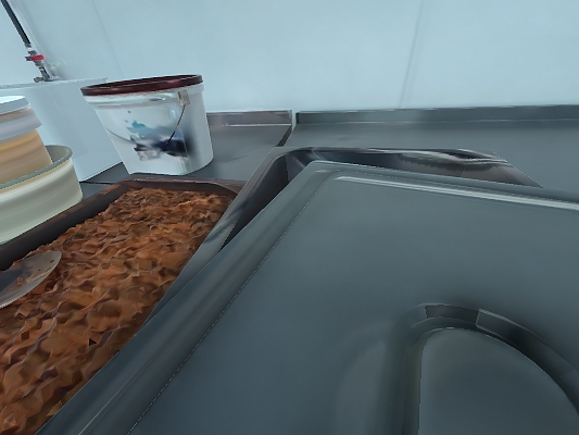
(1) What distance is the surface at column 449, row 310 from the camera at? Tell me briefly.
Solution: Close to 134 mm.
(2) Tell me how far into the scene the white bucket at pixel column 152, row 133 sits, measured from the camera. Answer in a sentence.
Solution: I'd say 527 mm.
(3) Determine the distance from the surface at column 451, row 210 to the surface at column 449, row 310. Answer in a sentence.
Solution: It comes to 102 mm.
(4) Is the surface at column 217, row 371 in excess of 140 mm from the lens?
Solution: no
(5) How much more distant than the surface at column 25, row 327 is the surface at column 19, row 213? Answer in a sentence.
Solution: It's 172 mm deeper.
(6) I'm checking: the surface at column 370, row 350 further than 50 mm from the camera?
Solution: yes
